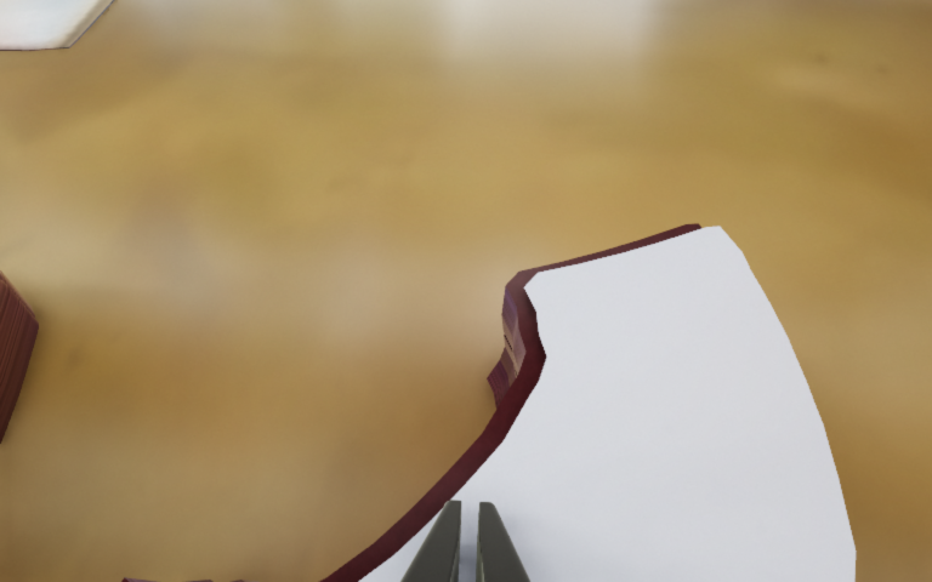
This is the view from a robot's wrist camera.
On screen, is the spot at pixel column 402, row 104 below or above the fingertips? Above.
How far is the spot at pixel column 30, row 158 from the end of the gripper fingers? 43.8 centimeters.
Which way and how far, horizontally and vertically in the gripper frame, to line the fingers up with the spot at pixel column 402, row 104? Left 6.6 centimeters / up 11.7 centimeters.
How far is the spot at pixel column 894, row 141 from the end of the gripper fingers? 41.7 centimeters.
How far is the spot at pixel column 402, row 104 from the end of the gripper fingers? 33.3 centimeters.
